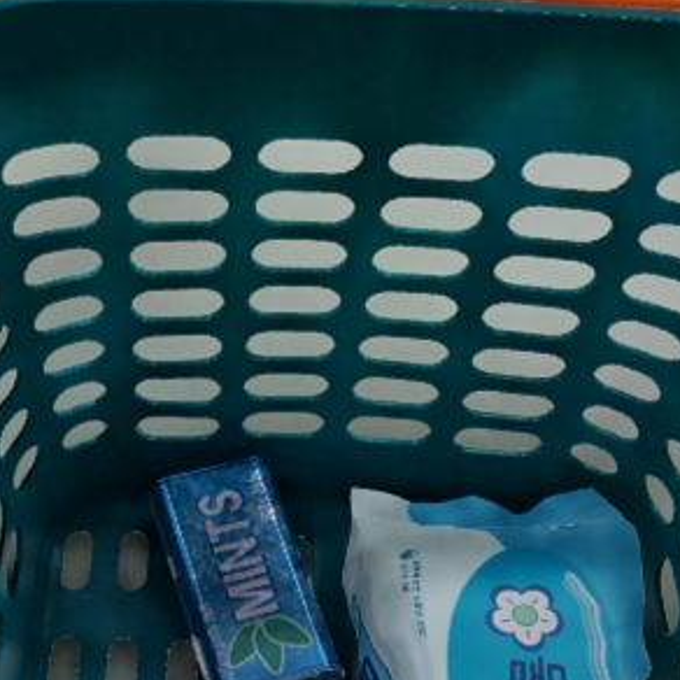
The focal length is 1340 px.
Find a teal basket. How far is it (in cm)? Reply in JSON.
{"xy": [601, 68], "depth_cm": 31.6}
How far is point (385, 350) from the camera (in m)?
0.49
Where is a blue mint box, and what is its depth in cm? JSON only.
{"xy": [250, 636], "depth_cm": 39.6}
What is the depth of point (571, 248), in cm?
36.0
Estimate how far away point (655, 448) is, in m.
0.40
